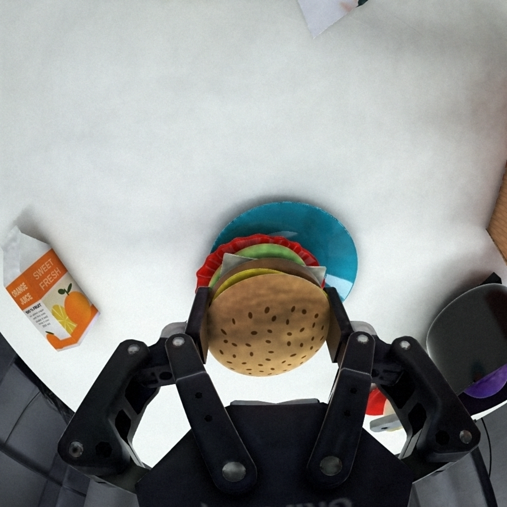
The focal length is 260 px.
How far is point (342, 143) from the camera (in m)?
0.138
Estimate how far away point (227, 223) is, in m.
0.162
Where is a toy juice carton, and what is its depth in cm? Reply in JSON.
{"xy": [65, 320], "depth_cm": 16.2}
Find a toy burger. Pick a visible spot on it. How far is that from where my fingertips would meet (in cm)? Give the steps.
Where the fingertips would meet: pixel (266, 295), depth ≈ 14.9 cm
Toy burger: pixel (252, 288), depth ≈ 11.6 cm
Forward = object depth − fingertip depth = 11.6 − 14.9 = -3.3 cm
Right of the fingertips ≈ -0.8 cm
Down from the fingertips ≈ -0.8 cm
Distance = √(forward² + right² + down²) = √((-3.3)² + (-0.8)² + (-0.8)²) = 3.5 cm
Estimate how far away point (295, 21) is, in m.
0.104
